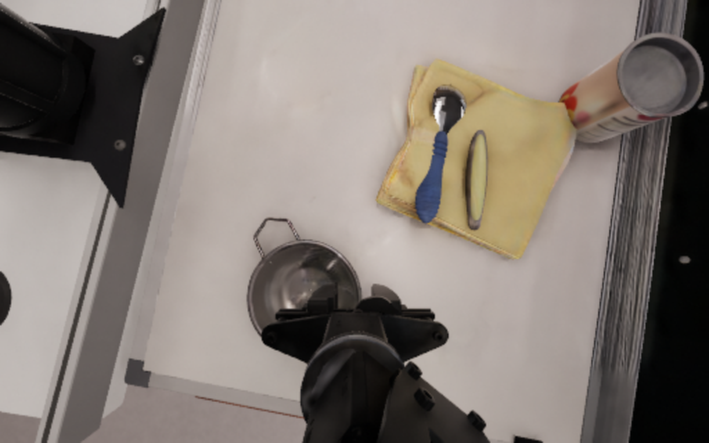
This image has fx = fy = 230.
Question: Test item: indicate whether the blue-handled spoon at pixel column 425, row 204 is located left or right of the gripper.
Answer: Right.

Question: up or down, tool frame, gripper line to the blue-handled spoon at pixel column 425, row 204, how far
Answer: 3.1 inches up.

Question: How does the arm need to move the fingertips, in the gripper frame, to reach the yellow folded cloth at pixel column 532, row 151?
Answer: 6.7 inches to the right, then 5.2 inches up, then 1.0 inches forward.

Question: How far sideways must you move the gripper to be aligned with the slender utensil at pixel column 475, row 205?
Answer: 4.3 inches to the right.

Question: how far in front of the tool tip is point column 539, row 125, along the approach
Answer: 0.8 inches.

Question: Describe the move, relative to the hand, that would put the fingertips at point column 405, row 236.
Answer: 2.0 inches to the right, then 2.0 inches up, then 1.4 inches forward.

